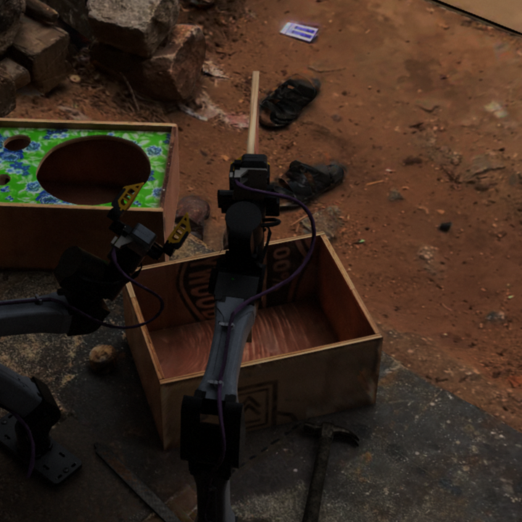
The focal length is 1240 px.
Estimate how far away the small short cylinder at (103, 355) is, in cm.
256.6
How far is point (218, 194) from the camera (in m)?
2.037
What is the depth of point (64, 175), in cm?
297.3
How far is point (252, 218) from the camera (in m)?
1.932
